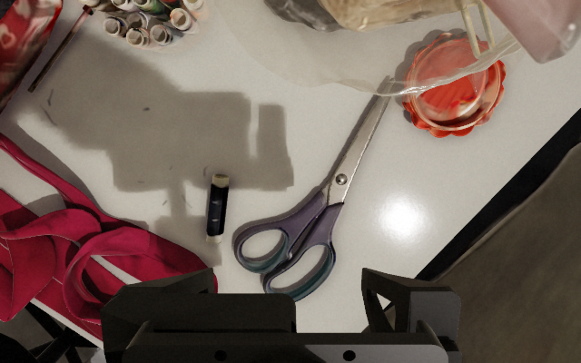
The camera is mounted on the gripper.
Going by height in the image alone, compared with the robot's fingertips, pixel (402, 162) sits higher.
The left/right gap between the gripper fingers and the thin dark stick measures 19.1 cm left.
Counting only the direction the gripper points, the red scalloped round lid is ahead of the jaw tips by 11.0 cm.
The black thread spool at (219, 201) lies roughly 11.5 cm from the fingertips.
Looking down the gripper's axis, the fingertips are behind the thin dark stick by 10.8 cm.
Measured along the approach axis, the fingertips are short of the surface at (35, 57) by 10.8 cm.
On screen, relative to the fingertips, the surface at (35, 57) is higher.
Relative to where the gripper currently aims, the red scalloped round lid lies 13.6 cm right and 9.3 cm up.
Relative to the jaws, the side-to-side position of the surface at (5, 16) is 20.3 cm left.
